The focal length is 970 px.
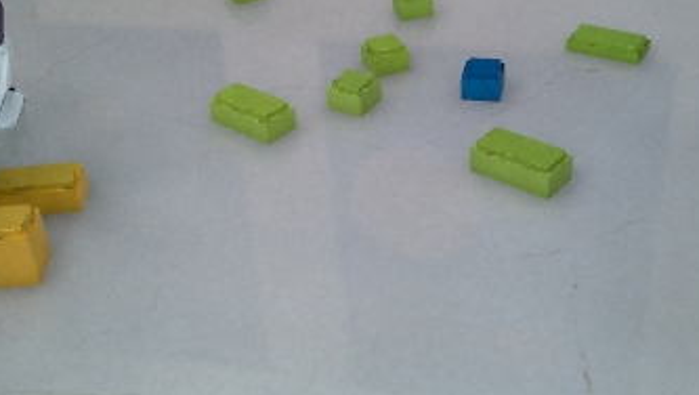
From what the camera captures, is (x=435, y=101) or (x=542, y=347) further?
(x=435, y=101)

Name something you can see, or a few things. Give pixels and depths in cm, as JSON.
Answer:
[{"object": "small yellow-orange toy brick", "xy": [22, 257], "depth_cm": 60.6}, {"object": "long yellow toy brick", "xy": [51, 188], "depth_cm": 67.3}, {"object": "small green toy brick", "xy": [383, 55], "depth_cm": 80.6}, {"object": "long green toy brick", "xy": [250, 112], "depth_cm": 73.7}]

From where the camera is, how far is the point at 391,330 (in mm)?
563

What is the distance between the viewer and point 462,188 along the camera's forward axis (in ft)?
2.21

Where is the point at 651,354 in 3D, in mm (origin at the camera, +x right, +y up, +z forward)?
(165, -85, 533)

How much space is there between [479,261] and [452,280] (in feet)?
0.08

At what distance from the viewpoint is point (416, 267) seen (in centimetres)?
60.7

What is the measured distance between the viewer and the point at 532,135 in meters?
0.72

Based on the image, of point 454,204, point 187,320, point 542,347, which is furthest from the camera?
point 454,204

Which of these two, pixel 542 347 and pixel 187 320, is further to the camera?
pixel 187 320

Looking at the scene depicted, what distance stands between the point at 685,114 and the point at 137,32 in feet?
1.67

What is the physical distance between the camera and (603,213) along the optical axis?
63.9 centimetres

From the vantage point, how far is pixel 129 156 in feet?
2.43

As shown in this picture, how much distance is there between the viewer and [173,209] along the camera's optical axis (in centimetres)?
67.9

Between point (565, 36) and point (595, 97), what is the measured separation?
112 millimetres

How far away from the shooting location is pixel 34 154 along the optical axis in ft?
2.47

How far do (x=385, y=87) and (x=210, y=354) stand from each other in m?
0.32

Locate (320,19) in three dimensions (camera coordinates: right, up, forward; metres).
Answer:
(-0.028, 0.170, 0.920)
